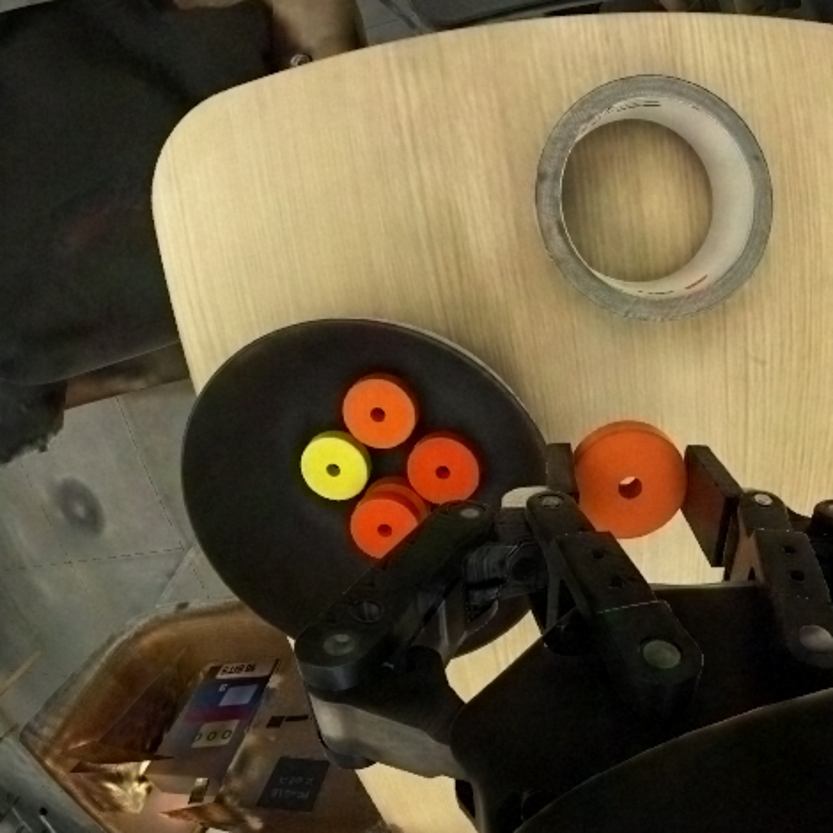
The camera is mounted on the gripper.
Prompt: am i left of the yellow ring located at <346, 488>
True or false?
Response: false

Prompt: how far is the hand from the grey tape roll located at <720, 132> at the finger tips
In centimetres, please. A rough figure will do.
Response: Approximately 13cm.

Prompt: Tell me the along-axis distance from the gripper's tips to the yellow ring located at <346, 488>. In centimetres, please. A rough figure will do.
Response: 9cm along the approach axis.

